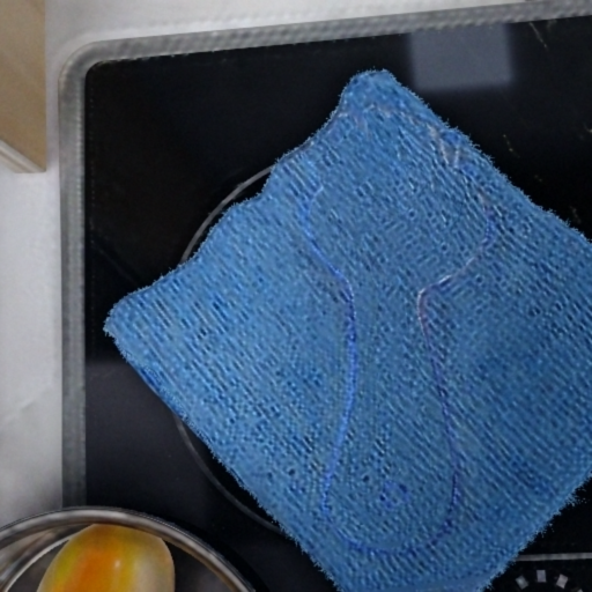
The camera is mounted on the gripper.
How far off is the blue cloth seen at [409, 349] from whoever took this picture?
Options: 25 cm | 36 cm | 17 cm
17 cm
Give me the range from the camera to the spot at pixel [213, 42].
Options: 86 cm | 19 cm | 180 cm | 41 cm
19 cm
What distance separates the spot at pixel [402, 191] from the blue cloth seen at [409, 349]?
Options: 4 cm | 2 cm | 9 cm | 1 cm
4 cm
I want to know how far the spot at pixel [157, 5] is from the spot at pixel [423, 368].
Options: 27 cm | 13 cm | 55 cm
13 cm
What distance separates the spot at pixel [157, 5] from the camera?
Options: 20 cm | 6 cm | 39 cm | 11 cm
20 cm
